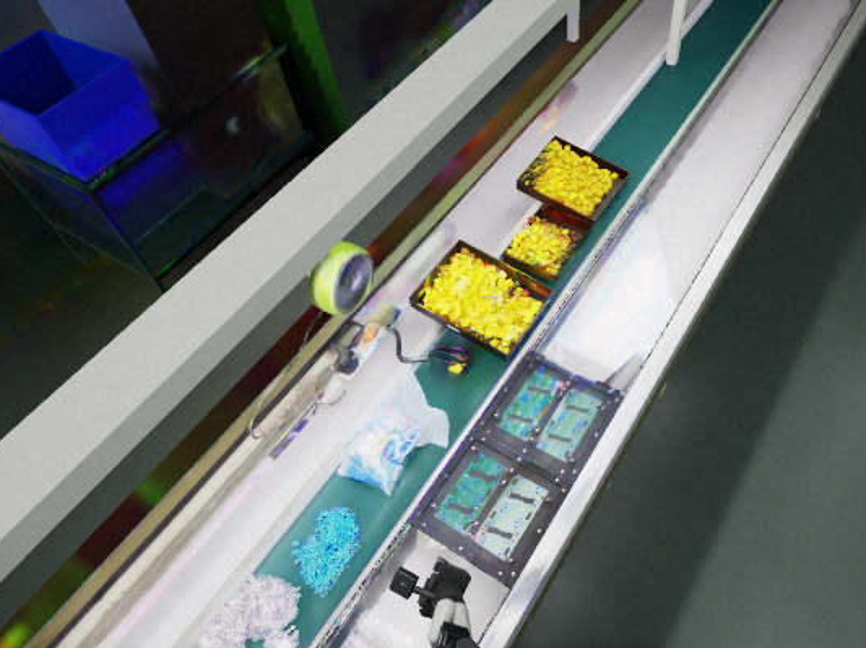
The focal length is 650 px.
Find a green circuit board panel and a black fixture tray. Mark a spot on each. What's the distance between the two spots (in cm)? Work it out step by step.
Green circuit board panel: pixel (470, 488), depth ≈ 144.6 cm
Black fixture tray: pixel (514, 460), depth ≈ 146.7 cm
Offset in the image plane ≈ 11.4 cm
Depth offset = 146.7 - 144.6 = 2.1 cm
Distance = √(offset in the image plane² + depth offset²) = √(11.4² + 2.1²) = 11.6 cm
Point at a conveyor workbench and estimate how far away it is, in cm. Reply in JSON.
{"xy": [613, 445], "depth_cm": 145.7}
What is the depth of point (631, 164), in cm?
200.8
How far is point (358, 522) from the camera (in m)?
1.422
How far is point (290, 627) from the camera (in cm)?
130.6
